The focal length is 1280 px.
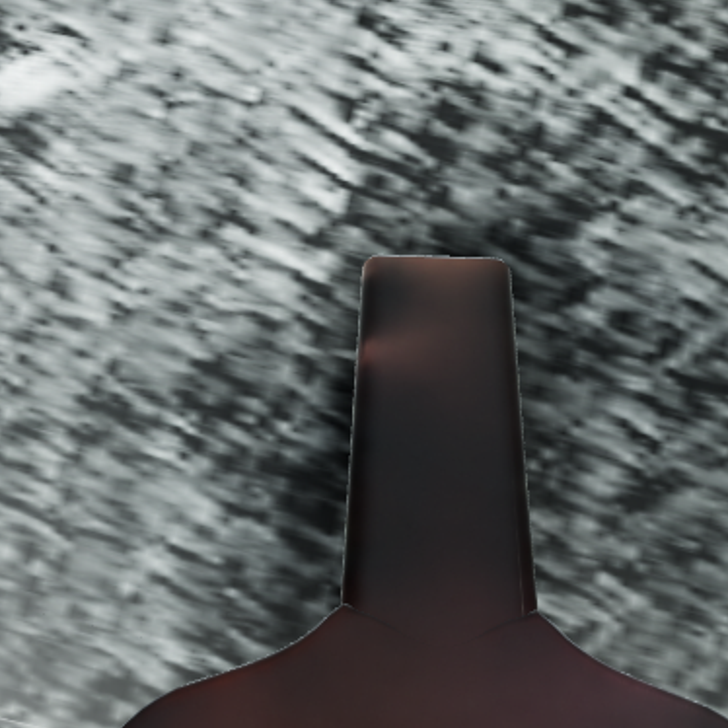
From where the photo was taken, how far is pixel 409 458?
8.4cm

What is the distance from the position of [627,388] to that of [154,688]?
1.89 inches

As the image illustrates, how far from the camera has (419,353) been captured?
9.0 cm

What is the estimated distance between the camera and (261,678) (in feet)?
0.24

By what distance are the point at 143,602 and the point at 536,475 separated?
1.40 inches

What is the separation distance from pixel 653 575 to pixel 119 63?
2.57 inches

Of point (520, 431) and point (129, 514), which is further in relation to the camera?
point (129, 514)

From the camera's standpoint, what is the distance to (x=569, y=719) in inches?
2.85

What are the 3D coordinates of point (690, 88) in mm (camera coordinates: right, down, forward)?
(29, -25, 113)

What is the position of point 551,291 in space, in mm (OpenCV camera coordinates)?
(17, -6, 112)

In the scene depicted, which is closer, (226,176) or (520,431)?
(520,431)

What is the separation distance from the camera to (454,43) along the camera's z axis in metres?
0.11

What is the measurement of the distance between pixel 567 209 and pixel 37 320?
0.05 m

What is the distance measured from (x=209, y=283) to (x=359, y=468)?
3.5 cm

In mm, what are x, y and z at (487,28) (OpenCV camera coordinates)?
(11, -30, 114)

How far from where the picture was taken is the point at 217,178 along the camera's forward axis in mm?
114

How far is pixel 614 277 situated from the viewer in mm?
112

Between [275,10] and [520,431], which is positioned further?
[275,10]

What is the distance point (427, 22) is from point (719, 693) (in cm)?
6.4

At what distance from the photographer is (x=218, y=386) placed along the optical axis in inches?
4.41

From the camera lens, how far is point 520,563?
7.9cm
